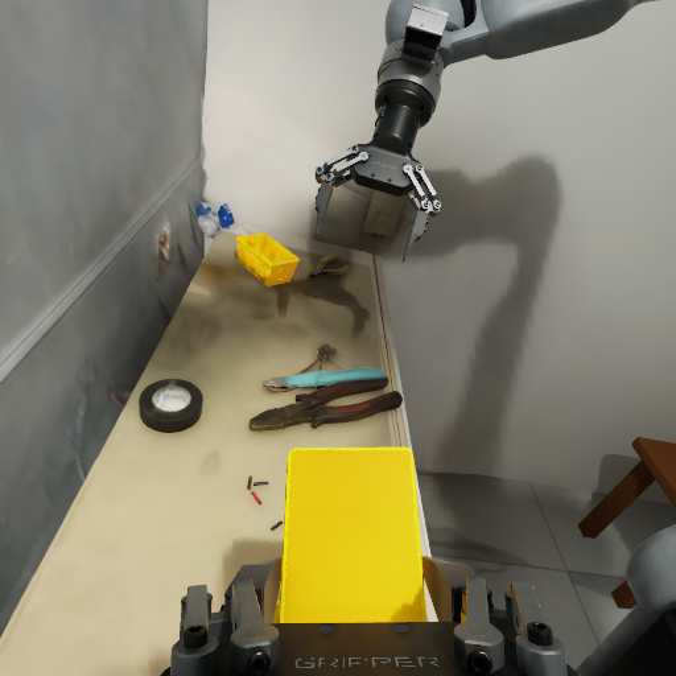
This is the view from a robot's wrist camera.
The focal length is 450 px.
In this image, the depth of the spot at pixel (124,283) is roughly 58.0 centimeters.
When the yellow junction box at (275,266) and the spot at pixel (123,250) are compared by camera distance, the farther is the yellow junction box at (275,266).
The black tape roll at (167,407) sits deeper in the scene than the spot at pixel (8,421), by 14.0 centimeters.
